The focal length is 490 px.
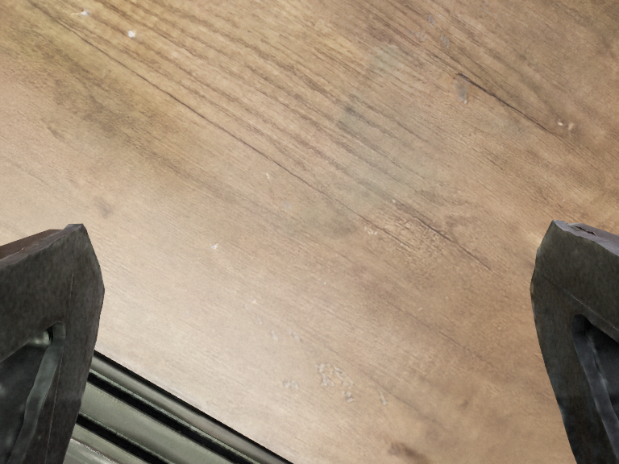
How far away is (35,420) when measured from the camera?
62 mm

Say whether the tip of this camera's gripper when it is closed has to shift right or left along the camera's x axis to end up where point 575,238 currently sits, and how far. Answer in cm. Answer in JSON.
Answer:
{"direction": "right", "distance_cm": 3.5}

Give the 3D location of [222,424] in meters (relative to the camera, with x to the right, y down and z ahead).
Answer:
(-0.062, 0.139, 0.353)

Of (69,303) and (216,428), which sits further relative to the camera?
(216,428)

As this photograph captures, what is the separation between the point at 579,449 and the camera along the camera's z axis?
0.068 m

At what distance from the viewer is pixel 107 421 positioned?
1.137 feet

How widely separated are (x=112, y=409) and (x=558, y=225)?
349 millimetres

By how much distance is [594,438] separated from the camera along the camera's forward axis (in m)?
0.064

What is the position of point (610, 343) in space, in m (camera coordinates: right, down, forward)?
(0.041, 0.015, 0.068)

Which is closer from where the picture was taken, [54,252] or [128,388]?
[54,252]

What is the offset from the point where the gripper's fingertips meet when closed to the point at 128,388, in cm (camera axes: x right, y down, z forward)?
(-12.9, 10.7, 26.8)

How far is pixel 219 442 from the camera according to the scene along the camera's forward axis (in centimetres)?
36.1

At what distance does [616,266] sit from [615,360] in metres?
0.016

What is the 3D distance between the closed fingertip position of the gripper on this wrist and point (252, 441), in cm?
31.7

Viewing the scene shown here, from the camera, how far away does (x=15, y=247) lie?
0.206 ft

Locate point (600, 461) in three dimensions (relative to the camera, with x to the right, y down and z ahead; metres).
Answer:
(0.037, 0.030, 0.063)

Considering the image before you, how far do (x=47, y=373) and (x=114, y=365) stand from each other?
308 mm

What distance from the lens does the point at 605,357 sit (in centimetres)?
6.7

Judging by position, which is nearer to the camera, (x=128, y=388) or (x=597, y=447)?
(x=597, y=447)

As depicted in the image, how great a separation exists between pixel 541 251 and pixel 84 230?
0.071 m

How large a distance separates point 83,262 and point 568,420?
7.5 cm

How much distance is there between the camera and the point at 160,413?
0.357m

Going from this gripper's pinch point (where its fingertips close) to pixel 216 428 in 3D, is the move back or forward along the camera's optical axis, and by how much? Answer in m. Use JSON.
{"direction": "forward", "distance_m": 0.272}

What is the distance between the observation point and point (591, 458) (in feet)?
0.213
